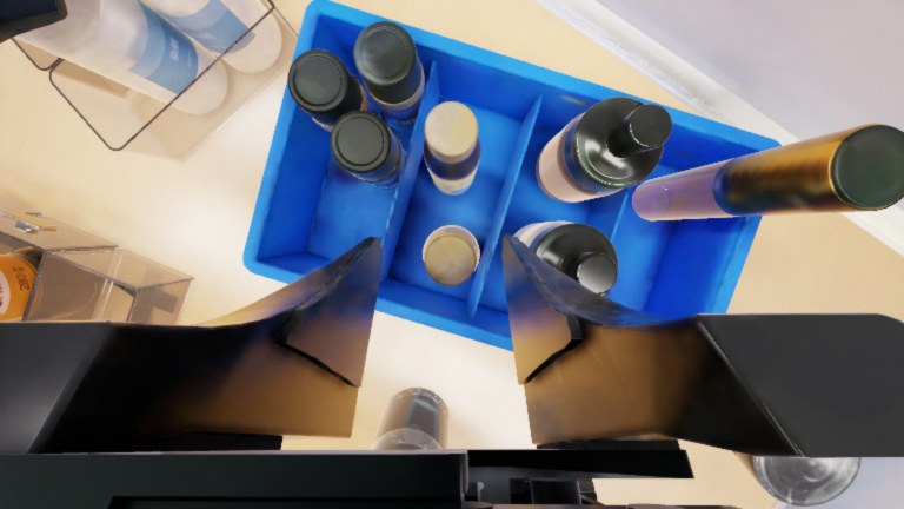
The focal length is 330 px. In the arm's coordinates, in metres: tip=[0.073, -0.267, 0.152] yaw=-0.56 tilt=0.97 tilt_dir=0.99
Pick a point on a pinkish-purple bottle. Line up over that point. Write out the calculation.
Pinkish-purple bottle: pixel (698, 185)
Where the gripper would land: (449, 232)
Error right in the picture: about 0.169 m
Error up in the picture: about 0.027 m
Picture right, in the arm's axes = (cos(yaw), sin(yaw)) = (cos(-0.56), sin(-0.56)) = (0.847, -0.531)
Picture up, in the arm's axes = (-sin(yaw), cos(yaw)) = (0.531, 0.847)
Move = error right * picture right + error up * picture up = 0.169 * (0.847, -0.531) + 0.027 * (0.531, 0.847) = (0.157, -0.067) m
Goal = tip + move = (0.073, -0.267) + (0.157, -0.067) = (0.230, -0.334) m
Length of the move = sqrt(0.157^2 + (-0.067)^2) = 0.171 m
Lined up before moving (within 0.02 m)? 0.171 >= 0.02, so no
